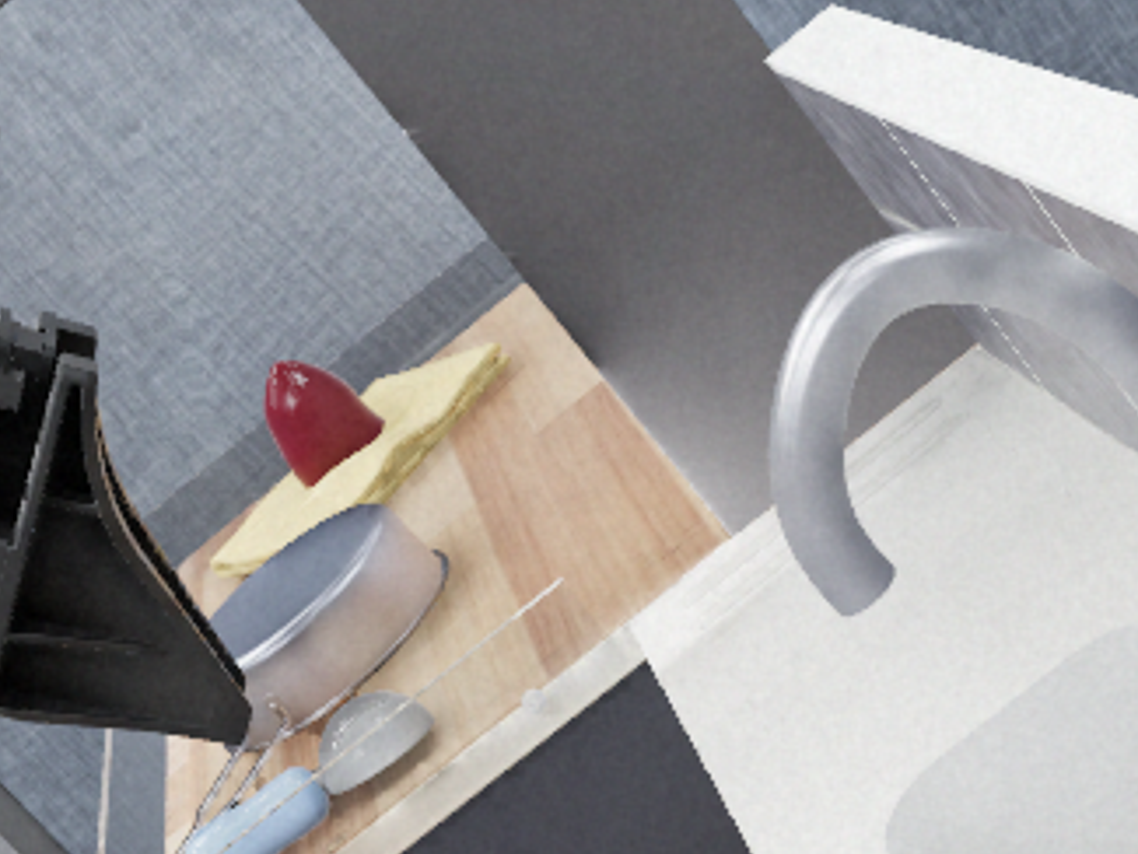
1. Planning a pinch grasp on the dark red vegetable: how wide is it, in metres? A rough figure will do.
0.04 m
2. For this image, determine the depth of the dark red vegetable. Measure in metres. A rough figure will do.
0.96 m
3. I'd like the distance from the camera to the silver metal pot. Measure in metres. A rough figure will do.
0.79 m
